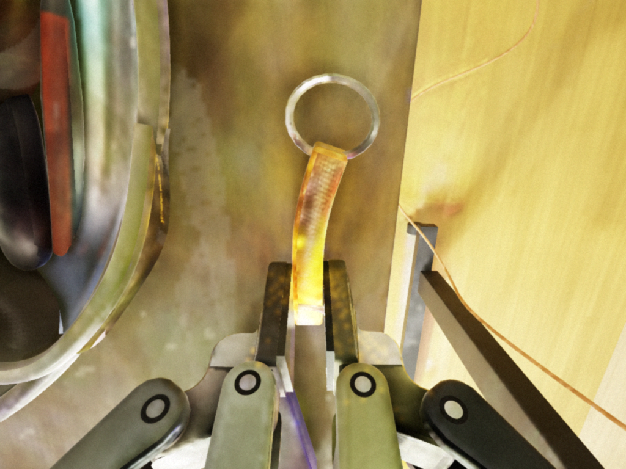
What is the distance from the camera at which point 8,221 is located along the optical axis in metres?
0.094

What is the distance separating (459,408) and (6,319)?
121mm

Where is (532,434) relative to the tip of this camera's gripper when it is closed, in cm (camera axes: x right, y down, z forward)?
(30.2, 25.8, 32.6)

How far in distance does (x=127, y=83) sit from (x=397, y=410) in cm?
10.5

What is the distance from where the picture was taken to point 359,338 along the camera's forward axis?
87 mm

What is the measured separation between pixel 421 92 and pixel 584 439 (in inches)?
56.02

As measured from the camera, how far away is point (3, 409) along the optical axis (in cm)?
9.6

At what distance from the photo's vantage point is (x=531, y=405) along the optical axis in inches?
18.38

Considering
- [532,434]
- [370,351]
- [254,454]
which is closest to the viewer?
[254,454]

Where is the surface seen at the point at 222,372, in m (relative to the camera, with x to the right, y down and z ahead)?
(-0.022, 0.034, 0.080)

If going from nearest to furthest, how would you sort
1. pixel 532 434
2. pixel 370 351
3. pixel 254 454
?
pixel 254 454, pixel 370 351, pixel 532 434

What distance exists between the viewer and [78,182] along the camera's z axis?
95 mm

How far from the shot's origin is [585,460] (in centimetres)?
39.3

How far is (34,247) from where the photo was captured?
0.097 meters

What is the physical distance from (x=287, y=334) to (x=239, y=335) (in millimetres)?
13

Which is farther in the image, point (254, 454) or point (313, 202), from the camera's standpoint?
point (313, 202)

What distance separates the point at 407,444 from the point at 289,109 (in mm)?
87

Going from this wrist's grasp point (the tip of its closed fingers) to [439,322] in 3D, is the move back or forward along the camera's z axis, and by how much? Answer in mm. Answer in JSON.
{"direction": "forward", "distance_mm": 639}

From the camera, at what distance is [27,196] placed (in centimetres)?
9.4

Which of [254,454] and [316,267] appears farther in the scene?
[316,267]

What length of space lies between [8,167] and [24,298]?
0.039 m

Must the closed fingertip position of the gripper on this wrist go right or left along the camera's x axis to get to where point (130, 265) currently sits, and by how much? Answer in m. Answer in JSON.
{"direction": "left", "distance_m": 0.039}

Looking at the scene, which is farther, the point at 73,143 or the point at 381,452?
the point at 73,143

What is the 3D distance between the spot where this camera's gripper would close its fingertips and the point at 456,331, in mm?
653

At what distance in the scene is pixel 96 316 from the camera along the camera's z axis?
7.5cm

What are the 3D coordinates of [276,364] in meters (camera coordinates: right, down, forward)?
(-0.009, 0.032, 0.080)

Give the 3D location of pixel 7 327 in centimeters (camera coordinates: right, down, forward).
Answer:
(-8.5, 2.6, 9.0)
